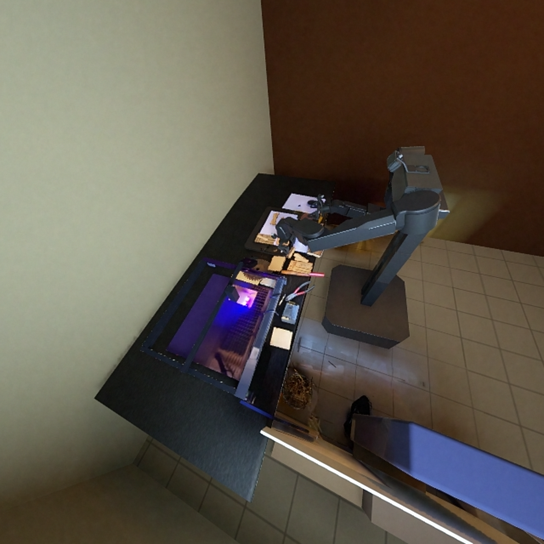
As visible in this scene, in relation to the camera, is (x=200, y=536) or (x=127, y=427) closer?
(x=200, y=536)

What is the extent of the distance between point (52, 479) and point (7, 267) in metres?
0.988

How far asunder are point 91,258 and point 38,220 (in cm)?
19.3

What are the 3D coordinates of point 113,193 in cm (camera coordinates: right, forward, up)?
(-65.5, 76.9, 32.5)

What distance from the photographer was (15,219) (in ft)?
1.824

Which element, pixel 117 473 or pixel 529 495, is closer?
pixel 529 495

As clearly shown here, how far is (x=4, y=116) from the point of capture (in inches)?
19.54

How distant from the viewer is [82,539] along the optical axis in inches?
28.45

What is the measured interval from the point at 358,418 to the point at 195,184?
65.38 inches

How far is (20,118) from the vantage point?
1.707 feet

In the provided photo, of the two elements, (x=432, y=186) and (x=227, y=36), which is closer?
(x=432, y=186)

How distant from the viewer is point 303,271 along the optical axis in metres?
1.108

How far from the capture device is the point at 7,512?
69.7 centimetres

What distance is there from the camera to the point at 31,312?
63.4 cm

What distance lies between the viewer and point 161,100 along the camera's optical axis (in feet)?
2.792

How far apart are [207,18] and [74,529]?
94.14 inches

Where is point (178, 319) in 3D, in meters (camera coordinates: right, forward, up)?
(-0.513, 1.026, -0.260)

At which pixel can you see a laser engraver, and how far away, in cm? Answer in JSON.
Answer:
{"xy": [268, 317], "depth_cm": 90.4}
